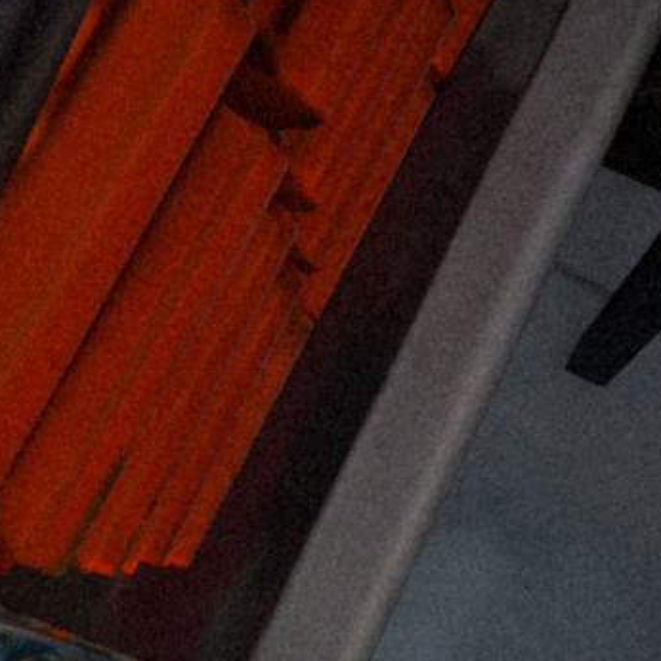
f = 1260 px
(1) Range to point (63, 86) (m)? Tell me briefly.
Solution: I'd say 0.130 metres.
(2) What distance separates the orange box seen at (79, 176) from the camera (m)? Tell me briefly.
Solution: It's 0.127 metres away.
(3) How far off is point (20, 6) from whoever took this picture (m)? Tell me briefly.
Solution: Depth: 0.118 metres.
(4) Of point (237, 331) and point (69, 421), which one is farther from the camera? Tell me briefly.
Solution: Point (237, 331).
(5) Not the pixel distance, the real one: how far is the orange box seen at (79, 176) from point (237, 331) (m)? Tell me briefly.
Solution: Roughly 0.093 metres.
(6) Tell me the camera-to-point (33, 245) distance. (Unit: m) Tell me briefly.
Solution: Estimated at 0.126 metres.
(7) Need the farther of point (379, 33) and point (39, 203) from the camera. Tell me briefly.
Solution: Point (379, 33), it's more distant.
